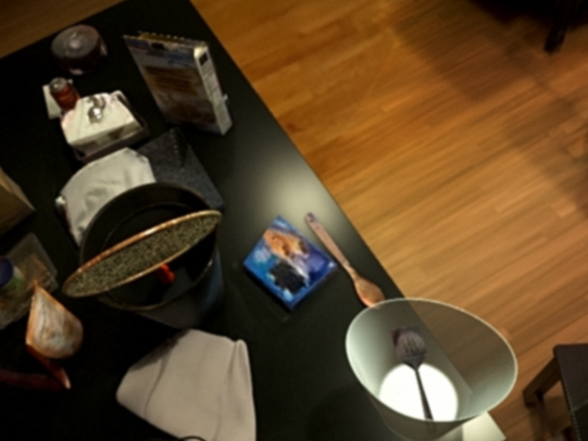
Measured from the camera, the tall cardboard package seen at 174,87 is 1.4 m away.
Checking the light gray cloth seen at 217,368 against the spot at 80,83, the farther from the camera turns out to be the spot at 80,83.
The spot at 264,291 sits 1.3 m from the camera.
Straight-line distance, the tall cardboard package seen at 174,87 to the light gray cloth seen at 217,368: 0.7 m.
Of the spot at 336,151 and the spot at 125,63, the more remote from the camera is the spot at 336,151.
Between the spot at 194,124 and the spot at 534,241, the object deeper in the scene is the spot at 534,241.
